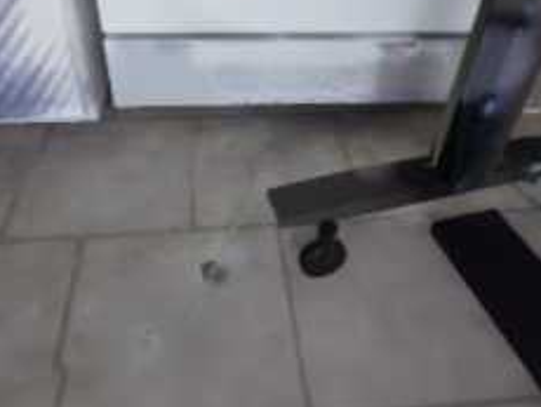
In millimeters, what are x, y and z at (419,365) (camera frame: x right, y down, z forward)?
(198, 209, 719)

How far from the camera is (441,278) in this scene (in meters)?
0.814

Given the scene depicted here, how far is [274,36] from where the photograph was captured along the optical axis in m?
0.898

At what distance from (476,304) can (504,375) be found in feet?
0.337

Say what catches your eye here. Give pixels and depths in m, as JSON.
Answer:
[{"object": "long white panel", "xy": [429, 67], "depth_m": 0.970}]

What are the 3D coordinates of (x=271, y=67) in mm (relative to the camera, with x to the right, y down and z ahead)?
(1, -268, 933)

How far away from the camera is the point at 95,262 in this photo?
793 mm

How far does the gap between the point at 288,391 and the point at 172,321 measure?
0.183 metres

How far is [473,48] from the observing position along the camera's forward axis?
63.4cm

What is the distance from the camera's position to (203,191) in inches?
35.70

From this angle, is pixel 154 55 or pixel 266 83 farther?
pixel 266 83

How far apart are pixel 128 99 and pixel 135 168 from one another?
14.1 cm

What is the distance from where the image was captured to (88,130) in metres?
1.001

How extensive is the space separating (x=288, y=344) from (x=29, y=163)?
58.4 centimetres

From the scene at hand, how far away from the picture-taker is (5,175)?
904 mm

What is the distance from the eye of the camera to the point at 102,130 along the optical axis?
1.004 m
